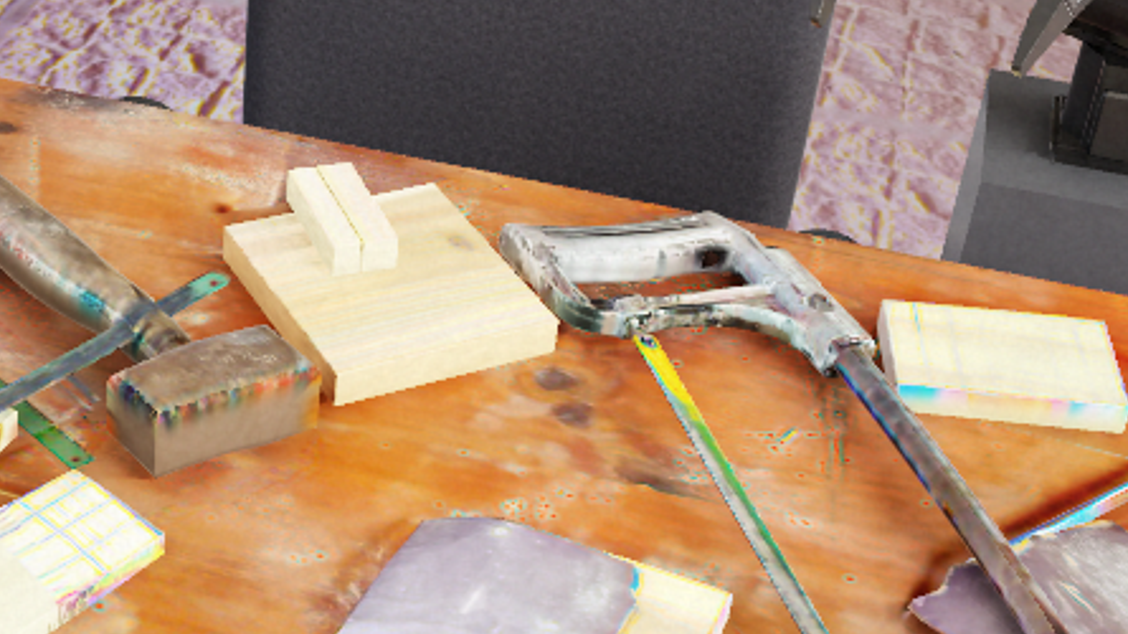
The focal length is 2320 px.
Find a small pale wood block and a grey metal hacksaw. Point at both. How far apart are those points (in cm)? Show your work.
Small pale wood block: pixel (368, 232), depth ≈ 115.5 cm
Grey metal hacksaw: pixel (713, 239), depth ≈ 119.7 cm
Offset in the image plane ≈ 17.7 cm
Depth offset = 119.7 - 115.5 = 4.2 cm
Distance = √(offset in the image plane² + depth offset²) = √(17.7² + 4.2²) = 18.2 cm
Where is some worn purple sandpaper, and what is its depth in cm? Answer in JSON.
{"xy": [1103, 564], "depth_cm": 104.1}
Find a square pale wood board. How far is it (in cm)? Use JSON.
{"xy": [462, 282], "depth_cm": 115.8}
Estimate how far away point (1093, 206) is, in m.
1.309
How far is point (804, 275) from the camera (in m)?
1.177
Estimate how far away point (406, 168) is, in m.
1.278
